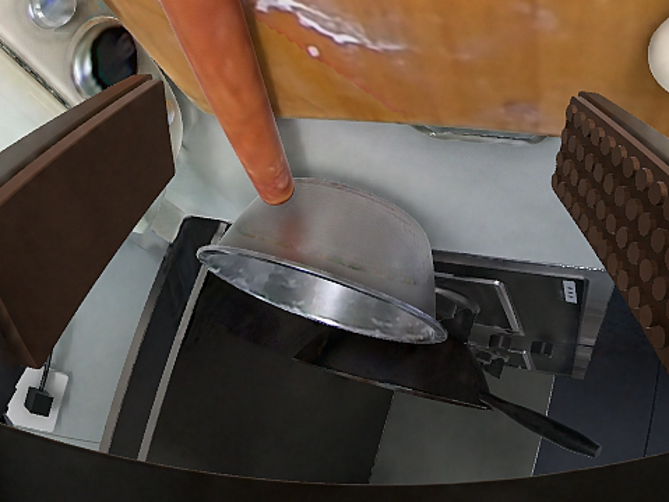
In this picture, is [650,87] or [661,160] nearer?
[661,160]

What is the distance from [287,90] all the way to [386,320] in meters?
0.33

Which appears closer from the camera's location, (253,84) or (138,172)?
(138,172)

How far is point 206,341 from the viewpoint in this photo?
650 millimetres

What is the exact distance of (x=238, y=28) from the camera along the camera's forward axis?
0.635 feet

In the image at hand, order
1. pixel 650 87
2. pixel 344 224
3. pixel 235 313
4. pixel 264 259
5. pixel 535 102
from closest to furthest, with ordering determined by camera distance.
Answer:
pixel 650 87, pixel 535 102, pixel 264 259, pixel 344 224, pixel 235 313

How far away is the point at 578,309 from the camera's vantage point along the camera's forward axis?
1.729 ft

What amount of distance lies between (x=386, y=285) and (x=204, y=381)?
1.363ft

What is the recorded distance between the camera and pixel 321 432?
3.200ft

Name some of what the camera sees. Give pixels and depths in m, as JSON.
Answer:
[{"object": "silver steel mixing bowl", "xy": [376, 248], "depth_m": 0.363}, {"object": "dark wok", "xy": [380, 362], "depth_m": 0.549}]

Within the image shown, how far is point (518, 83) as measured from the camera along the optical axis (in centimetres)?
19.2

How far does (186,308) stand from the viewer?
2.055 ft

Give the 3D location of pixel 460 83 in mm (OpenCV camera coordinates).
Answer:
(60, -81, 208)

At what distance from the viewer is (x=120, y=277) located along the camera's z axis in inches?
24.45

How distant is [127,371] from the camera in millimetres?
630

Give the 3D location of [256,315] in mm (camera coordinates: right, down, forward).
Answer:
(-127, 104, 743)

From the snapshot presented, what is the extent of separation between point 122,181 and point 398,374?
1.658 feet

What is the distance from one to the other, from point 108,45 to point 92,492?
290 millimetres
